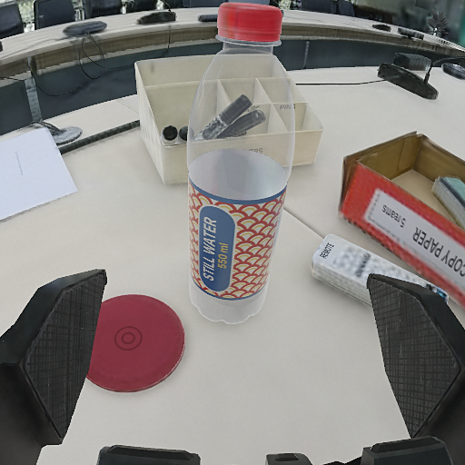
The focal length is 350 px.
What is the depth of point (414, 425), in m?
0.069
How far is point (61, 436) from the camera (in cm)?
7.1
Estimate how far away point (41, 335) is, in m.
0.066
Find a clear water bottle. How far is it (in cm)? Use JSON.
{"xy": [239, 111], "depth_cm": 15.9}
